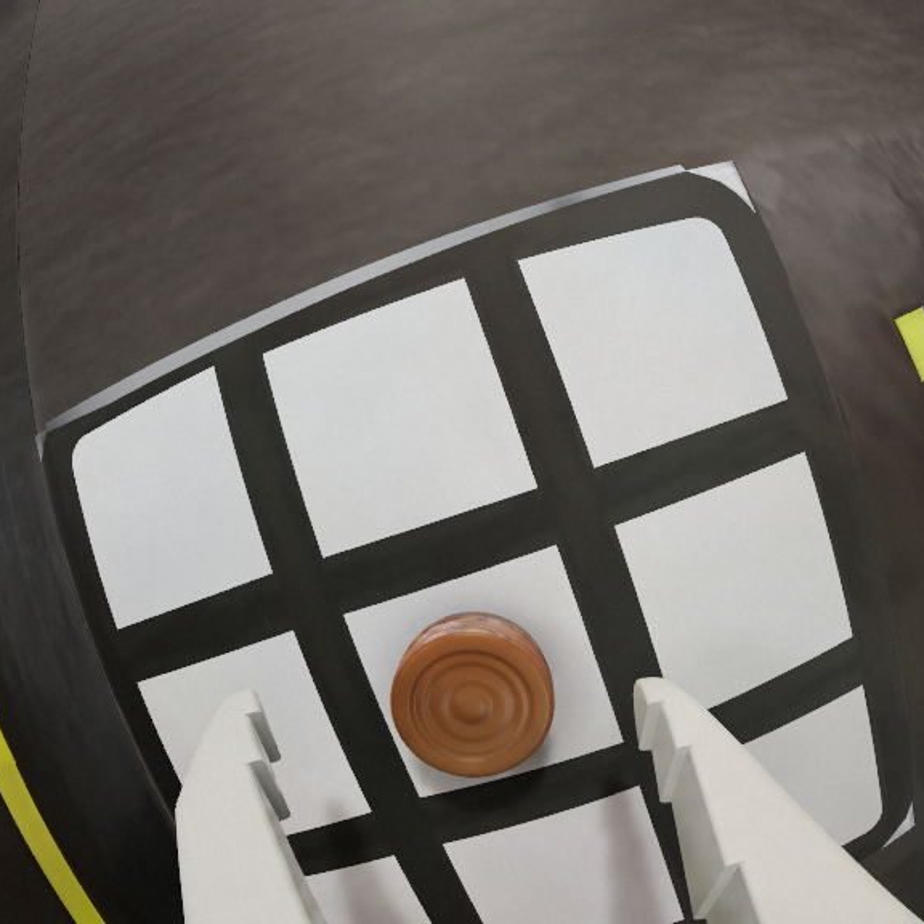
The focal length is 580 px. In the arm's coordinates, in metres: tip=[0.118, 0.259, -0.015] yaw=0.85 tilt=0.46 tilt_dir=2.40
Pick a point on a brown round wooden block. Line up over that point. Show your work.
Brown round wooden block: pixel (459, 676)
Where the gripper would land: (536, 636)
Gap right in the picture ~ -0.016 m
Gap up in the picture ~ -0.003 m
Picture right, in the arm's axes = (cos(yaw), sin(yaw)) = (cos(0.85), sin(0.85)) = (0.660, 0.751)
Picture up, in the arm's axes = (-sin(yaw), cos(yaw)) = (-0.751, 0.660)
Move = gap right * picture right + gap up * picture up = -0.016 * (0.660, 0.751) + (-0.003) * (-0.751, 0.660) = (-0.008, -0.014) m
Goal = tip + move = (0.118, 0.259) + (-0.008, -0.014) = (0.110, 0.245) m
Length of the move = sqrt((-0.008)**2 + (-0.014)**2) = 0.016 m
Lined up before moving (within 0.02 m)? 0.016 < 0.02, so yes
